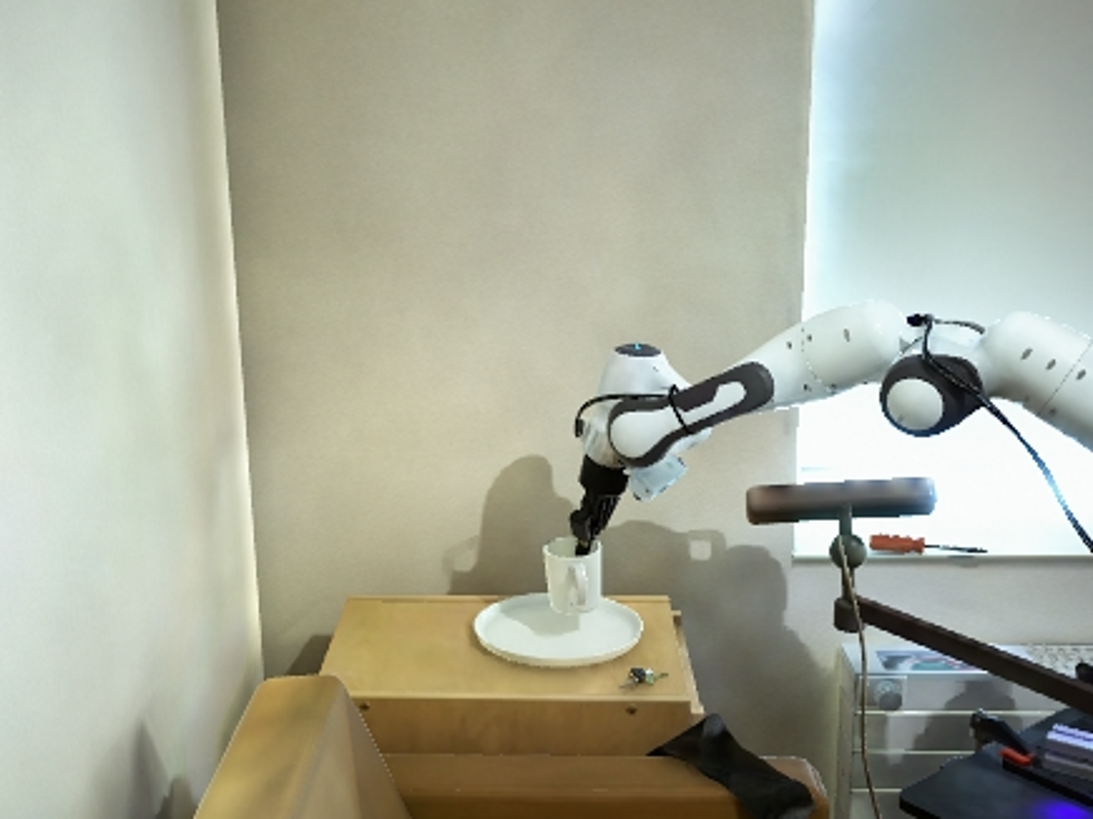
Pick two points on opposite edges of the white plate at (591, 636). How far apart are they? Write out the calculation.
Physical span ≈ 26.3 cm
Edge pixels: (475, 629), (642, 629)
Span in the image = 642 - 475 = 167 px
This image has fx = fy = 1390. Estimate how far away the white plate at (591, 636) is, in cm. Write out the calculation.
Depth = focal length × physical span / span in the image = 1390 × 26.3 / 167 = 218.9 cm
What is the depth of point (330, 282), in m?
2.354
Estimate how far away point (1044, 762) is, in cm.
171.8
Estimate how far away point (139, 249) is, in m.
1.827
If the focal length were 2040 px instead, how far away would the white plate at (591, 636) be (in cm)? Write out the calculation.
Depth = focal length × physical span / span in the image = 2040 × 26.3 / 167 = 321.3 cm
